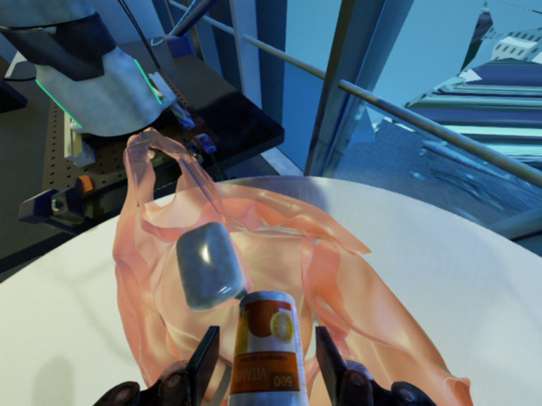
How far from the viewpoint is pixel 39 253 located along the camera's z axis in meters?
0.25

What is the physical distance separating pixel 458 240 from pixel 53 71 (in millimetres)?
617

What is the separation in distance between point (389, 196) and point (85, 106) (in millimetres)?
522

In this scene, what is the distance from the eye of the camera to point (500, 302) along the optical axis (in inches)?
7.32

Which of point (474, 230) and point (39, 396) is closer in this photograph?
point (39, 396)

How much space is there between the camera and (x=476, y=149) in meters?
0.54

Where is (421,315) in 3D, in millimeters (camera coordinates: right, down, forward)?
(166, 124, 180)

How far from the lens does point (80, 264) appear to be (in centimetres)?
21.3

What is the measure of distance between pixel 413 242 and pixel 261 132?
1.121 ft

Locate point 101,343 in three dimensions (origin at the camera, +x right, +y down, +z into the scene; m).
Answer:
(-0.177, 0.147, 0.172)

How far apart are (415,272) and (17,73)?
124.9 centimetres

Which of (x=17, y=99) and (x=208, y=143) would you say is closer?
(x=208, y=143)

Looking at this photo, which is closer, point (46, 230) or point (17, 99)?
point (46, 230)

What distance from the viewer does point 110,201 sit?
10.98 inches

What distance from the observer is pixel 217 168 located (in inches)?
12.23

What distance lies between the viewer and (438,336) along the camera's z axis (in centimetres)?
17.1

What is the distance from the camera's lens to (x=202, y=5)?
0.51 meters
